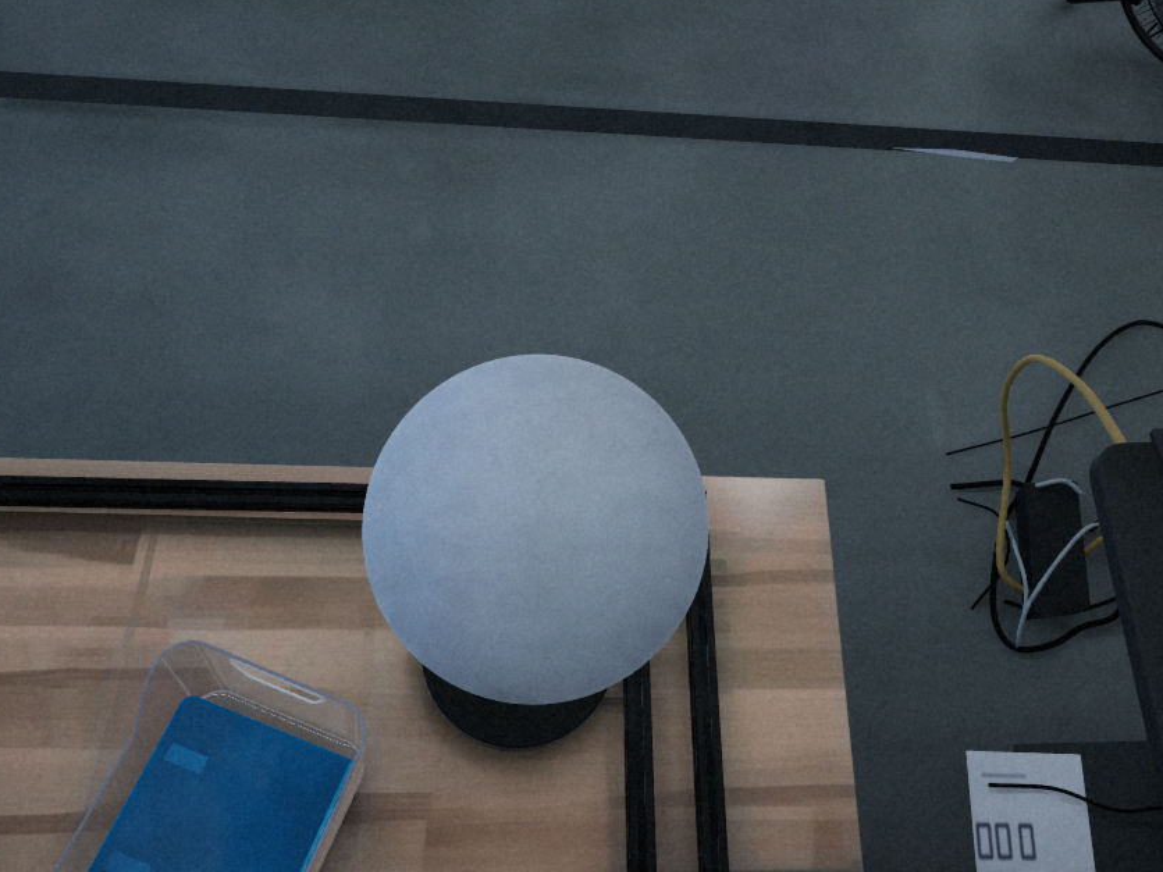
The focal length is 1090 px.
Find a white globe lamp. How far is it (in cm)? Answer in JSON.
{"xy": [534, 588], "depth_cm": 52.1}
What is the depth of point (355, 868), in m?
0.80
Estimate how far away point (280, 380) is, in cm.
178.2
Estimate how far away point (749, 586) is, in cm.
93.5
